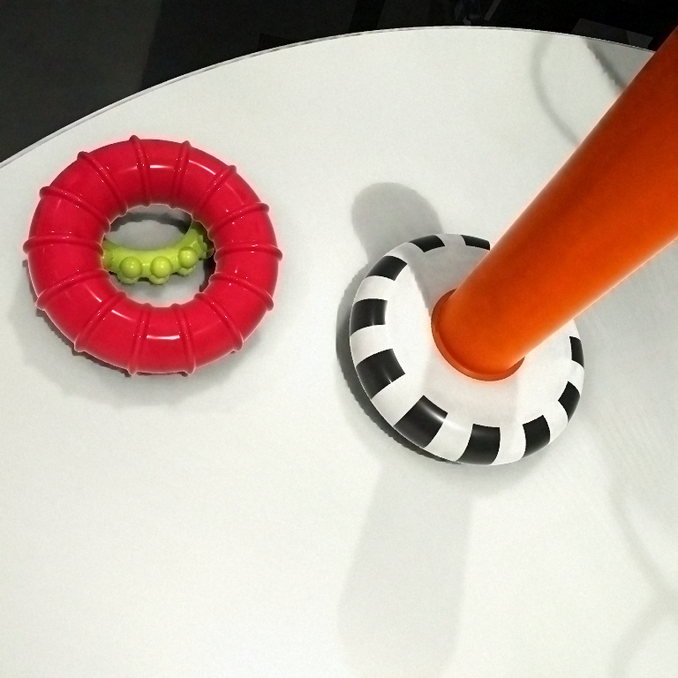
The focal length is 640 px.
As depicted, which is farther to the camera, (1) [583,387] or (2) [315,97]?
(2) [315,97]

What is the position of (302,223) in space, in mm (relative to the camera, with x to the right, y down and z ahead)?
(-17, -54, 301)

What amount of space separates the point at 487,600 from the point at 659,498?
98 millimetres

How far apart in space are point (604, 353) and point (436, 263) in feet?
0.34

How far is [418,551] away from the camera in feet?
0.82

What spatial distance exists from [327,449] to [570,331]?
4.62 inches

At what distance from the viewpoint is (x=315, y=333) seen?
0.28 metres

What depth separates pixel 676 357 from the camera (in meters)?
0.32

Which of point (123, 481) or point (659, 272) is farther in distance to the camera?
point (659, 272)

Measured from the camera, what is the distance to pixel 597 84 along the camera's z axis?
0.40 metres

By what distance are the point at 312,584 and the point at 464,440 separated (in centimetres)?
7.7

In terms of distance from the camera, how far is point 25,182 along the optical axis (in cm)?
27.4

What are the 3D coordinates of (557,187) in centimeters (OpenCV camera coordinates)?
(6.3, -4.4, 18.7)

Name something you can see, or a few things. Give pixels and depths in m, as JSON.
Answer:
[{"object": "orange post", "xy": [472, 375], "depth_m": 0.258}, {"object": "red ring", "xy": [55, 265], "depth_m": 0.226}]

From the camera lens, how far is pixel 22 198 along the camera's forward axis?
0.27 meters

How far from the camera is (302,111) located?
0.33 m

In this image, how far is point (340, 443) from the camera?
260 mm
